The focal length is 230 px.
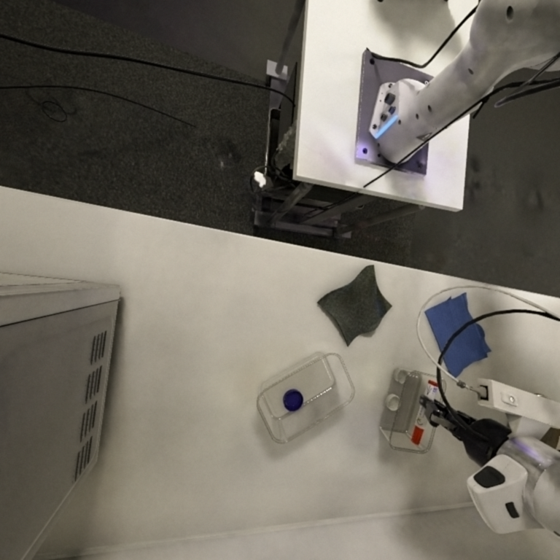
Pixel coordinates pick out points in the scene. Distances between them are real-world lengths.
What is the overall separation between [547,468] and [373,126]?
75.7cm

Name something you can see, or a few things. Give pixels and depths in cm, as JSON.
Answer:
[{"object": "blue bottle cap", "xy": [295, 401], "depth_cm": 47.4}, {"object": "clear container", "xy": [319, 384], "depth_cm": 48.8}, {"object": "dark cloth", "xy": [362, 300], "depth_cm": 50.2}]

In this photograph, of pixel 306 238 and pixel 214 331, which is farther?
pixel 306 238

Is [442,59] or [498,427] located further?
[442,59]

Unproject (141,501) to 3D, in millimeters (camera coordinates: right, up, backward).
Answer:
(-245, -391, -409)

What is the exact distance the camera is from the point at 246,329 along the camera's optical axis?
0.45 m

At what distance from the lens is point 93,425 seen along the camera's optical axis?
0.33 m

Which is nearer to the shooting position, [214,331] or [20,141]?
[214,331]

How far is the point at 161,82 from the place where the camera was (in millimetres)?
1211

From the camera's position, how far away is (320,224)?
1388 millimetres

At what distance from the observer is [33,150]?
108.2 centimetres

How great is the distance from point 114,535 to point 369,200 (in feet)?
3.37

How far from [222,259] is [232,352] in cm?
17.9

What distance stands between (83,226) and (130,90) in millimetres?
1263

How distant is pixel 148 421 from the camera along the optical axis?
1.342 feet

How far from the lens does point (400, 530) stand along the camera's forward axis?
0.51 meters

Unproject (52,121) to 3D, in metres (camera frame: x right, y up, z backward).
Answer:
(-1.077, 0.752, -1.098)

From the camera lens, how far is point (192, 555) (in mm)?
405
